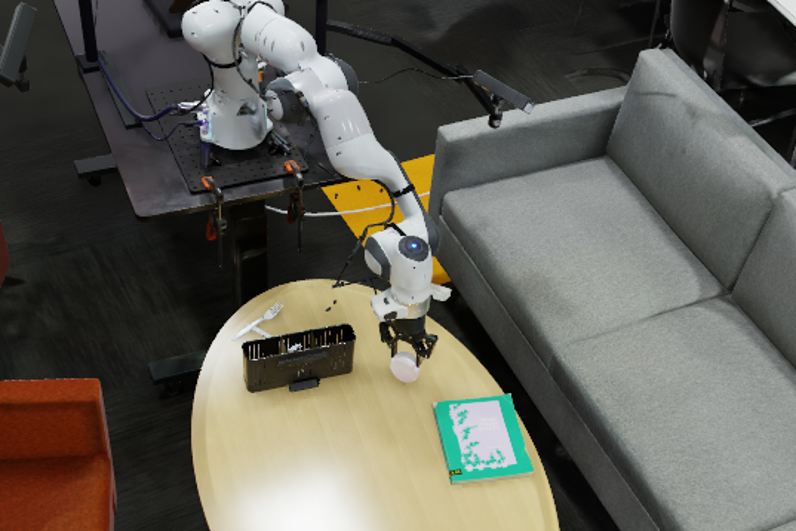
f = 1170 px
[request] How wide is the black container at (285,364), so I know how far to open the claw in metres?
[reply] 0.11 meters
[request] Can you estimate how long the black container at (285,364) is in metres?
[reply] 0.26 meters
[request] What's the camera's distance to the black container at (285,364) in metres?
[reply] 2.68 meters
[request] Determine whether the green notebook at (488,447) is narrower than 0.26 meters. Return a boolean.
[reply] true
